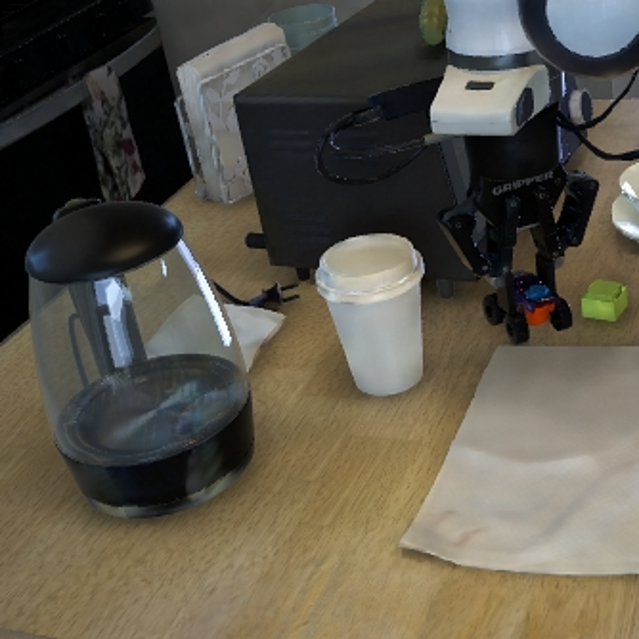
For the white paper cup at pixel (387, 368) versus the glass electric kettle at pixel (175, 398), the deeper object is the white paper cup.
The object referred to as the glass electric kettle at pixel (175, 398) is roughly 23.0 cm long.
The glass electric kettle at pixel (175, 398) has a width of 14.5 cm.
Looking at the toy monster truck and the white cloth napkin at pixel (609, 496), the camera sits closer to the white cloth napkin.
